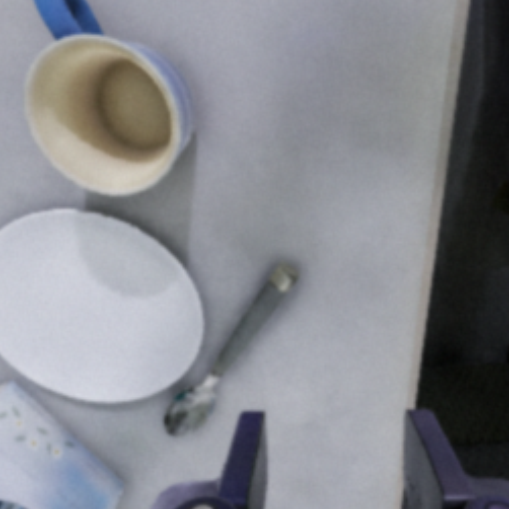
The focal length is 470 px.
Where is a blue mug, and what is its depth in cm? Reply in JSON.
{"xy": [108, 88], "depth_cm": 23.9}
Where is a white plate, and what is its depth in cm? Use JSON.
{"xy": [69, 293], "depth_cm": 29.9}
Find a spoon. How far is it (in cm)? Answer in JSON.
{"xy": [264, 305], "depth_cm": 30.4}
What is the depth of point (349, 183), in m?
0.280
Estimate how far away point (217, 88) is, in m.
0.251
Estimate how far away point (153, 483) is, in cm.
39.7
